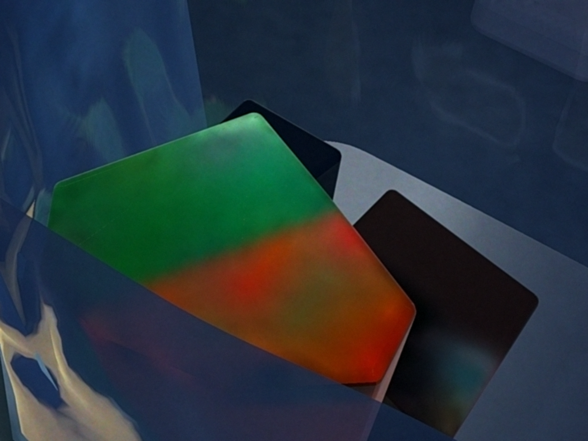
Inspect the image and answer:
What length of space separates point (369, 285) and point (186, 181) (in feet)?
0.178

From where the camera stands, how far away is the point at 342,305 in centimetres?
23.4

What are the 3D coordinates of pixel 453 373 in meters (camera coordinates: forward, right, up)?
(0.303, 0.050, -0.047)

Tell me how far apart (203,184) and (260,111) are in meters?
0.118

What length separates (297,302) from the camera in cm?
23.4

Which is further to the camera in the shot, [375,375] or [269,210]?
[269,210]

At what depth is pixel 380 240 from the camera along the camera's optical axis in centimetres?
32.6

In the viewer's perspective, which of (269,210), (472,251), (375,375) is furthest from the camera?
(472,251)

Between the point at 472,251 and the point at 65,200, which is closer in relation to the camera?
the point at 65,200

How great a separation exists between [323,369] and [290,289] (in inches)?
0.85

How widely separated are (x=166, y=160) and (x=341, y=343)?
67mm

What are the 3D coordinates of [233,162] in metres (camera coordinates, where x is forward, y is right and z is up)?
(0.254, -0.016, 0.015)

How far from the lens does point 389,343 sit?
230 millimetres

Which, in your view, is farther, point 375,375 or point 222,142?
point 222,142

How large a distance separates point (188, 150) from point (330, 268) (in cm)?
5.0

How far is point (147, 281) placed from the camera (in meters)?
0.235

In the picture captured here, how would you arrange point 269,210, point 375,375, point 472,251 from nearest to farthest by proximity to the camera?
point 375,375 < point 269,210 < point 472,251

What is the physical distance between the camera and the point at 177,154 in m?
0.254

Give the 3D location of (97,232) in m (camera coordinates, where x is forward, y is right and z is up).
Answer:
(0.241, -0.049, -0.003)

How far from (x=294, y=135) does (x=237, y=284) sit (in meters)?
0.132

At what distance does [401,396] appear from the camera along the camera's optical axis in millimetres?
298

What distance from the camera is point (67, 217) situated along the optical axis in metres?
0.242

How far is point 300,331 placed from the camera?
230mm
